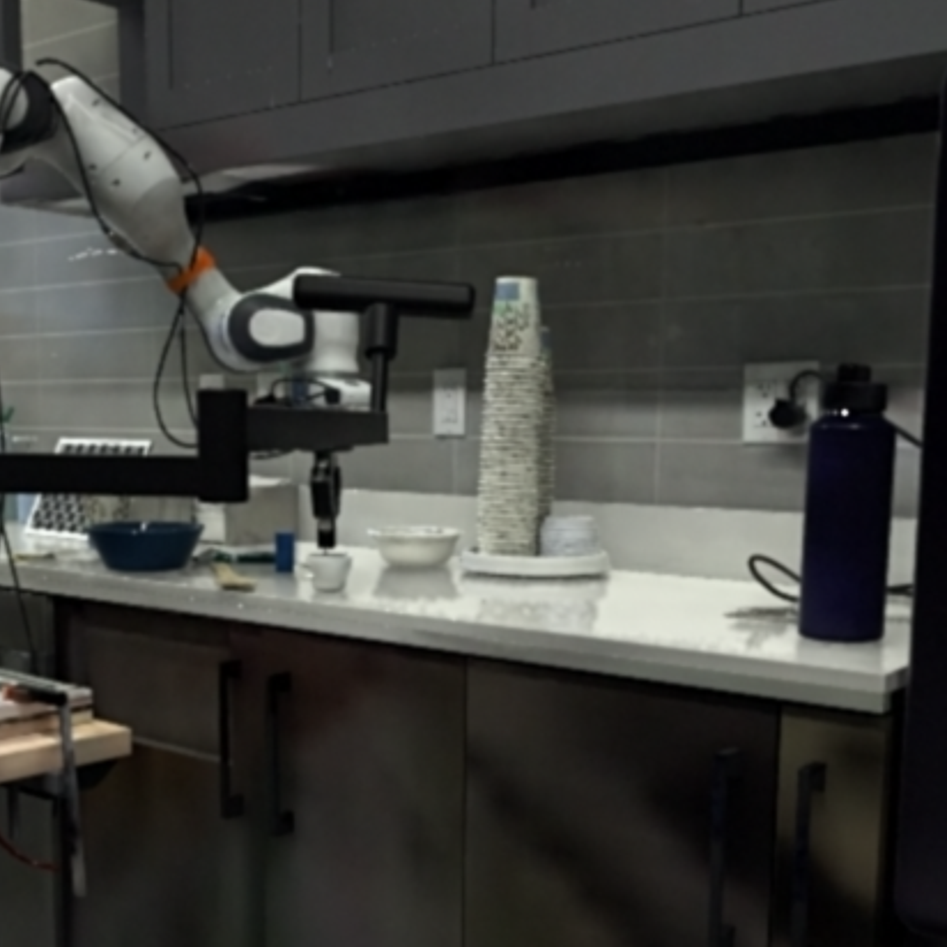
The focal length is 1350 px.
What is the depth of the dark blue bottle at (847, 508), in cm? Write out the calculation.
True span ≈ 24.1 cm
Edges: (840, 643), (853, 411)
Apparent span = √((853 - 840)² + (643 - 411)²) = 232 px
Distance from the camera = focal length × true span / apparent span = 1350 × 24.1 / 232 = 140.2 cm
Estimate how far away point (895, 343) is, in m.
1.829
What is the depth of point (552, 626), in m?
1.525
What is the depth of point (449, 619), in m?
1.576
